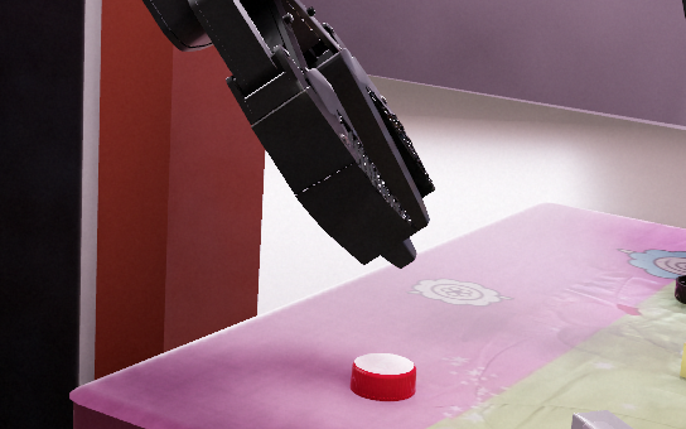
camera distance the spot at 136,162 minus the spot at 23,251 (inches)	13.6
nearer the camera, the red bottle cap located at 387,384 or the spot at 192,196	red bottle cap located at 387,384
proximity winner the spot at 227,95 vs the spot at 58,86	spot at 58,86
sensor-to-spot at 92,210 distance (inches)	51.1
depth of the spot at 225,9 (inches)	19.0
